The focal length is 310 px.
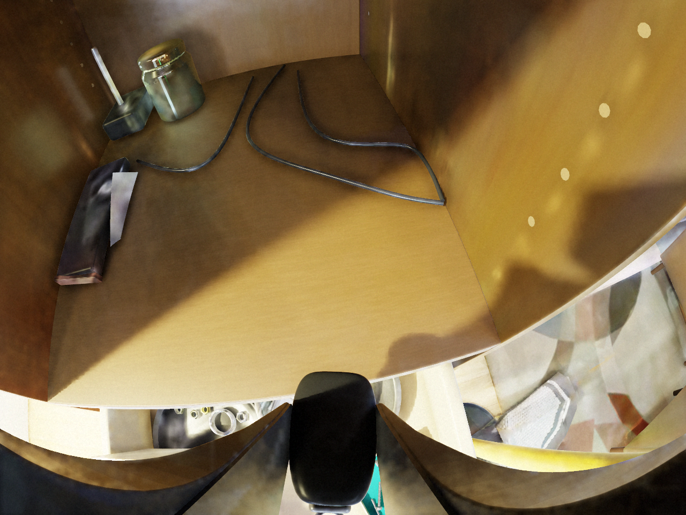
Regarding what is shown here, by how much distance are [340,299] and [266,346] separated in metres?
0.05

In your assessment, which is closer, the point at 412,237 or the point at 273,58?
the point at 412,237

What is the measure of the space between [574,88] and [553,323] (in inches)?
60.48

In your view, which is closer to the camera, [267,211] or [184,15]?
[267,211]

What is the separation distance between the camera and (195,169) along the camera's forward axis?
23.8 centimetres

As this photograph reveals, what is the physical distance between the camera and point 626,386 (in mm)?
1013

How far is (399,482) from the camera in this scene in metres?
0.06

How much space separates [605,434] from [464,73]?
5.705 ft

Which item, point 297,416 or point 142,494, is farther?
point 297,416

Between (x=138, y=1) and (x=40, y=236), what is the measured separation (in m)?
0.27

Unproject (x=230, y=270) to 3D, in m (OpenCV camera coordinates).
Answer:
(-0.074, 0.009, 0.192)

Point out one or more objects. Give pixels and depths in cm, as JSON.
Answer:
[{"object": "upright metal rod stand", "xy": [126, 122], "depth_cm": 26.4}, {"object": "flat whitish strip", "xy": [127, 182], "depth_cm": 23.1}, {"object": "dark cord", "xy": [163, 169], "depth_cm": 24.0}, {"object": "key fob", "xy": [337, 457], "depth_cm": 9.1}, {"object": "jar", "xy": [177, 91], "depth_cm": 25.4}, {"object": "dark rectangular block", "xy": [87, 268], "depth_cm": 18.0}]

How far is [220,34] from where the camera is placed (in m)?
0.28

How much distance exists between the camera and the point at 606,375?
3.487ft

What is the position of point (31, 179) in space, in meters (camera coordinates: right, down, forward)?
(-0.268, -0.067, 0.158)

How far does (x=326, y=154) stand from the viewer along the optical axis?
0.24 m

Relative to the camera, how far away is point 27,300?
14.6 centimetres

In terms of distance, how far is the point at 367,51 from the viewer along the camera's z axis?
306mm
